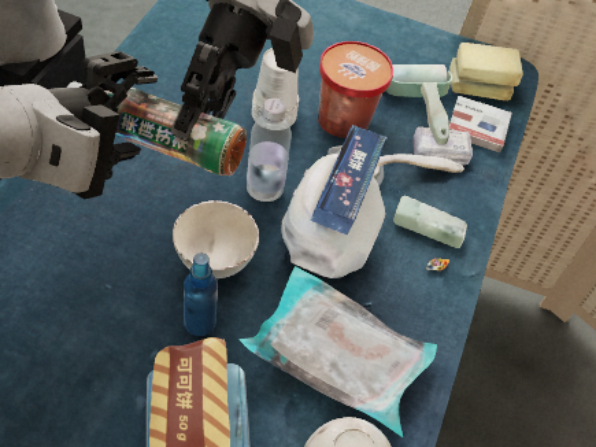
[request] What's the z-distance of the spot at (233, 95) from the camera? In m, please.
[reply] 1.015 meters.
[request] I need to know: is the sponge at (487, 92) nearer the camera than the tea bottle at (211, 137) is? Return a boolean.
[reply] False
[request] nearer the camera? the dark blue long box at (336, 203) or the spot at (365, 102)
[reply] The dark blue long box at (336, 203).
[request] How far do you reckon the sponge at (487, 92) is from the spot at (232, 39)? In m, please.
[reply] 0.620 meters.
[request] Camera distance of the blue spray bottle at (196, 296)? In m, please.
[reply] 0.979 meters.
[request] between the spot at (470, 91) and the spot at (313, 268) which is further from camera
[reply] The spot at (470, 91).
[request] If you stretched a string from the tea bottle at (211, 137) straight to the spot at (463, 102), how long would it be? In m, please.
[reply] 0.609 meters.
[request] Distance of the spot at (463, 102) from the lens? In m, please.
[reply] 1.367 meters.
